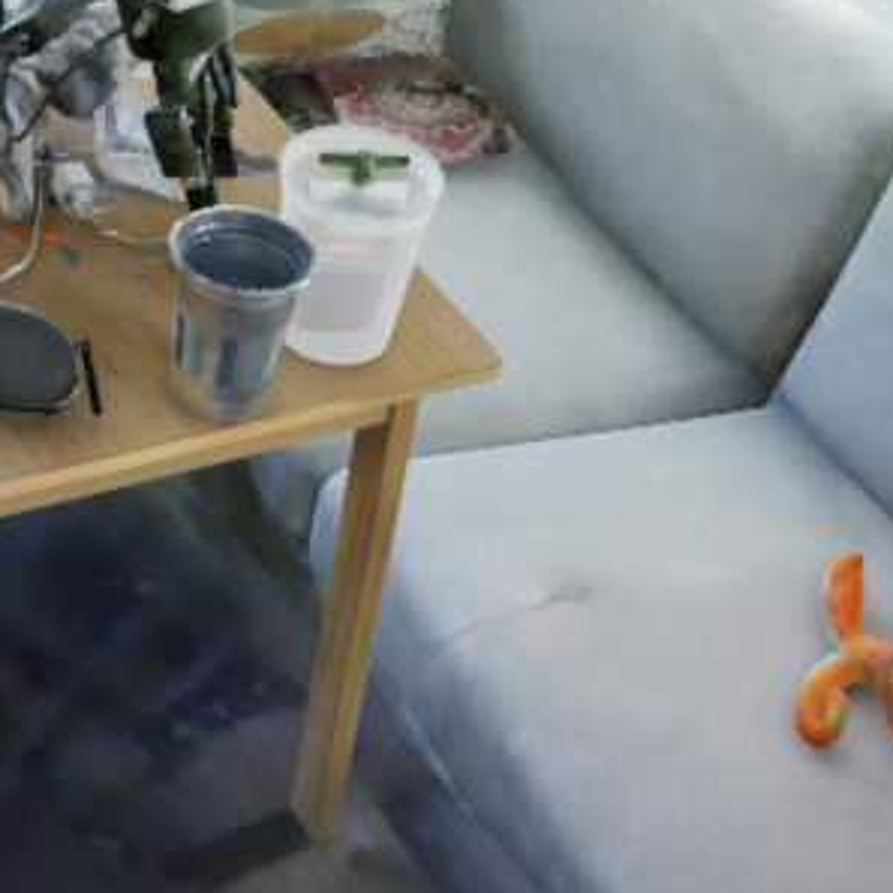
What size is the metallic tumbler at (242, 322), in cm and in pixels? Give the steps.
True span ≈ 14.5 cm
Endpoints: (242, 207), (242, 420)
Span in the image = 420 - 207 = 213 px
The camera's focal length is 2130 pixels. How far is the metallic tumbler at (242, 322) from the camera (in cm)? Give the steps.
Distance = focal length × true span / span in the image = 2130 × 14.5 / 213 = 145.0 cm
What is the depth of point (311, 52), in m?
2.708
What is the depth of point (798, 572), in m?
2.194
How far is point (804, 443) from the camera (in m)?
2.382
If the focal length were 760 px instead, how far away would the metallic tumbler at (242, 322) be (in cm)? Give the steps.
Distance = focal length × true span / span in the image = 760 × 14.5 / 213 = 51.7 cm
